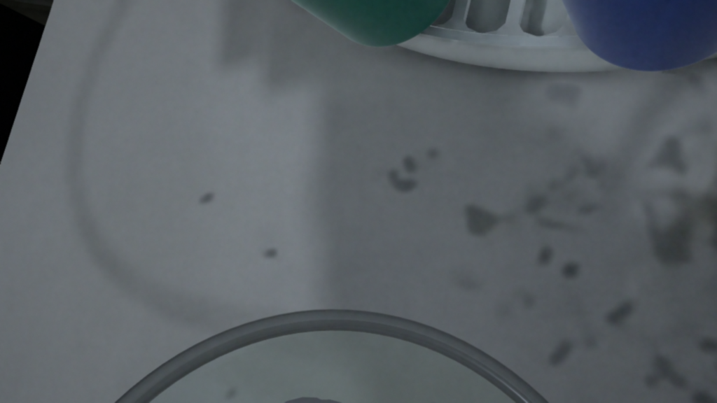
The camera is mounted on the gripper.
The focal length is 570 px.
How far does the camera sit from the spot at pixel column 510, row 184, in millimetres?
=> 219 mm
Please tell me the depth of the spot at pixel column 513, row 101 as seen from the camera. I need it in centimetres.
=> 22.5 cm
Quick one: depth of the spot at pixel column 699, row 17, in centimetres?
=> 13.7 cm
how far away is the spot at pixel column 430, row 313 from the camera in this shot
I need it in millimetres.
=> 223 mm
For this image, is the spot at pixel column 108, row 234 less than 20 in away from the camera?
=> yes
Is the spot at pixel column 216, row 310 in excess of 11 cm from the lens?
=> yes
